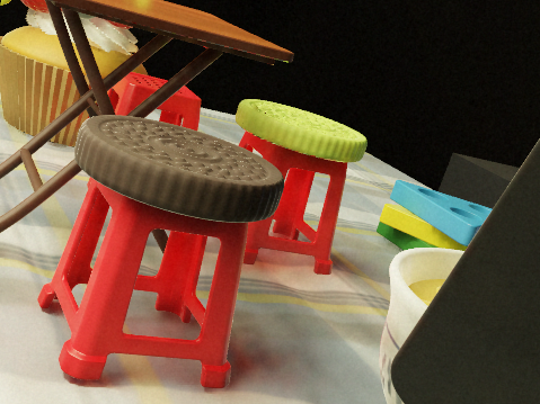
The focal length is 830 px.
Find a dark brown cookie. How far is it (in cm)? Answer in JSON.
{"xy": [246, 188], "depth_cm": 16.2}
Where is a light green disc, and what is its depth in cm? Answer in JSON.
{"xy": [306, 134], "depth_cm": 25.5}
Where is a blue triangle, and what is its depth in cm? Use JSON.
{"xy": [440, 216], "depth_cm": 32.3}
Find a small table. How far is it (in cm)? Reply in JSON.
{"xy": [131, 9], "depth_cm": 19.5}
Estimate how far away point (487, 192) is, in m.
0.662
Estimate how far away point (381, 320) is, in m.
0.255
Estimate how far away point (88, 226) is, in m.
0.196
